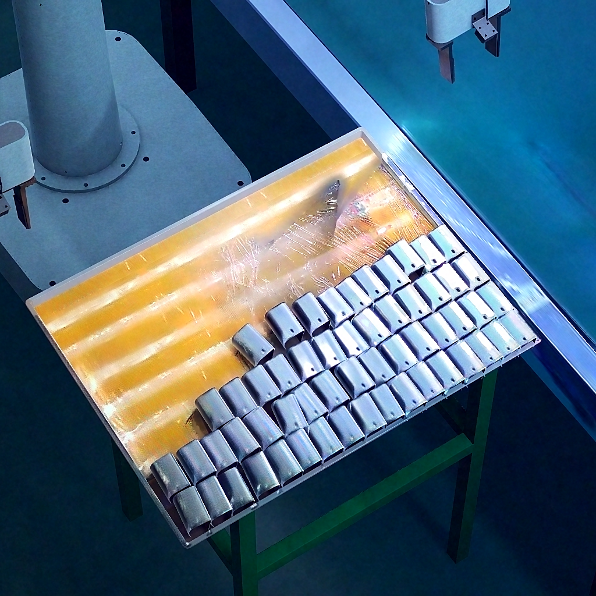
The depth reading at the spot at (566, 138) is three hundred thirty-three centimetres.
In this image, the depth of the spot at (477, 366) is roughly three hundred one centimetres.
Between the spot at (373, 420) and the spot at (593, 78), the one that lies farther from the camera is the spot at (593, 78).
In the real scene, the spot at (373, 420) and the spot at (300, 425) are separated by eleven centimetres, point to point.
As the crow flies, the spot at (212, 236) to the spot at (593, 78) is seventy-six centimetres.
